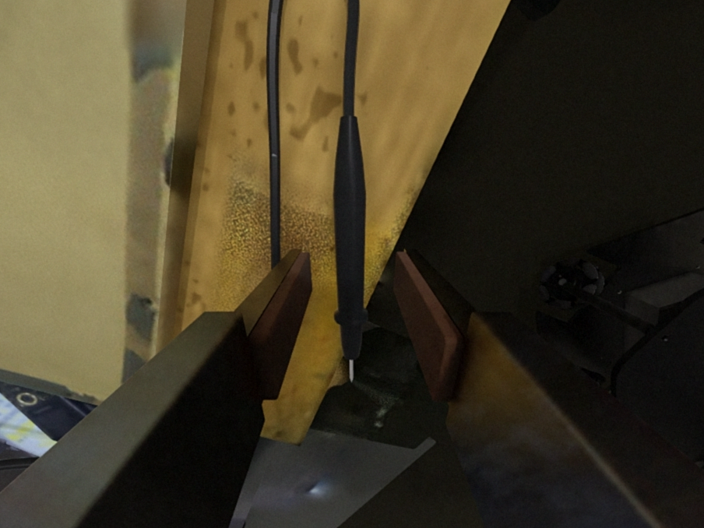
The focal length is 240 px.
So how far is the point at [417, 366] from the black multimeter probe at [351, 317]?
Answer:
8.0 inches
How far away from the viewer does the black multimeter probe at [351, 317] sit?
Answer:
3.6 inches
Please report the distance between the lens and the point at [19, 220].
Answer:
2.9 inches
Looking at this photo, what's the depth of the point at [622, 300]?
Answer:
22.8 inches
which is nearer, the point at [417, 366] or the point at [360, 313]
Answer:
the point at [360, 313]
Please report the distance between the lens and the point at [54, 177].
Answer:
2.7 inches
